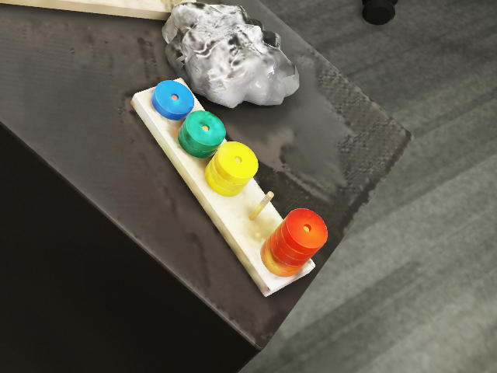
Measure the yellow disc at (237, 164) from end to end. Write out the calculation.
Actual span ≈ 3.7 cm
Edge pixels: (219, 146), (251, 178)
Span in pixels = √((251 − 219)² + (178 − 146)²) = 45 px
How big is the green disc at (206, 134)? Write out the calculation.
Actual span ≈ 3.7 cm
Edge pixels: (188, 115), (218, 146)
Span in pixels = √((218 − 188)² + (146 − 115)²) = 43 px
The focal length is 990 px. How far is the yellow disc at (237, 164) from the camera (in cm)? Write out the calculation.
Distance from the camera = focal length × actual span / span in pixels = 990 × 3.7 / 45 = 81.4 cm
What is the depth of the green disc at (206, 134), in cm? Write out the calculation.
Distance from the camera = focal length × actual span / span in pixels = 990 × 3.7 / 43 = 85.2 cm
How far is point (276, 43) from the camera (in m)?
0.922
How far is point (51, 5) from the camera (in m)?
0.864
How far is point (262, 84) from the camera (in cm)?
87.7
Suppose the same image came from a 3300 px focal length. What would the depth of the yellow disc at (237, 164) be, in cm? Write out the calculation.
Distance from the camera = focal length × actual span / span in pixels = 3300 × 3.7 / 45 = 271.3 cm
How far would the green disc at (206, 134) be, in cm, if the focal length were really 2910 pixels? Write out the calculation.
Distance from the camera = focal length × actual span / span in pixels = 2910 × 3.7 / 43 = 250.4 cm
